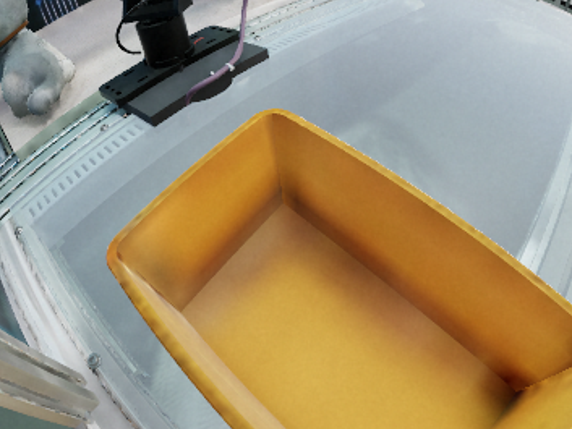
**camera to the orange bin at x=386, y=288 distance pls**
23.1cm

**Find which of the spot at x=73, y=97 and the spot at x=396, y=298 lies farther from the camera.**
the spot at x=73, y=97

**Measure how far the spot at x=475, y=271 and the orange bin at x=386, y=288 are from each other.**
7.5cm

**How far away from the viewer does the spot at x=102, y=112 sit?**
41.8cm

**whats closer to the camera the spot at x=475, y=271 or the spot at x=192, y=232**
the spot at x=475, y=271

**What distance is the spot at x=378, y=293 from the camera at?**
22.9cm

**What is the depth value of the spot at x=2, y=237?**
30.5cm

